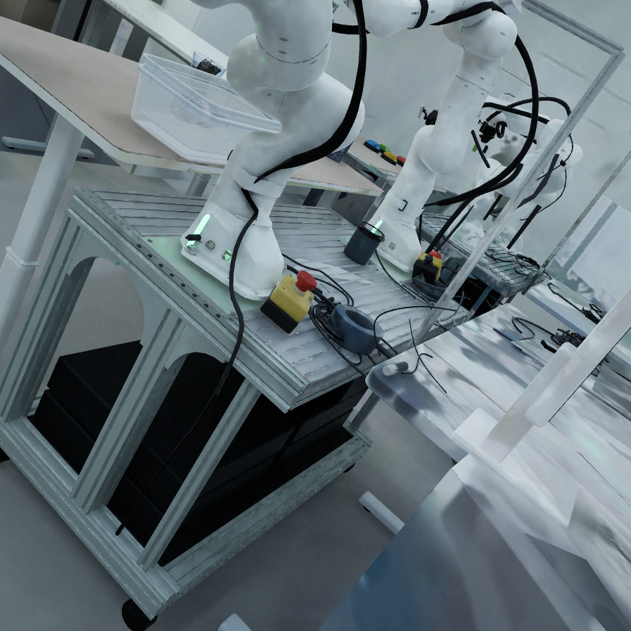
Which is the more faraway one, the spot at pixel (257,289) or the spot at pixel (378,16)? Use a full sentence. Ranking the spot at pixel (257,289) and the spot at pixel (378,16) by depth, the farther comes out as the spot at pixel (378,16).
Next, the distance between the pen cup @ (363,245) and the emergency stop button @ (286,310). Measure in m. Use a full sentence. The real-world distance between the pen cup @ (363,245) and the emergency stop button @ (286,310) is approximately 0.67 meters.
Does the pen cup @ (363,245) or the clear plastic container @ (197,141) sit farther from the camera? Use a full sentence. Checking the pen cup @ (363,245) against the clear plastic container @ (197,141), the farther from the camera turns out to be the pen cup.
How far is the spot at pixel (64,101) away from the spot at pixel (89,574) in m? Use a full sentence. The vector from the spot at pixel (64,101) to the spot at pixel (89,574) has a length of 0.98 meters.
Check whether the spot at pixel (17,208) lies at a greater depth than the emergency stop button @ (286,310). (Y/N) Y
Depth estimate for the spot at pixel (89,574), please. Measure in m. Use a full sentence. The spot at pixel (89,574) appears at a camera distance of 1.35 meters.
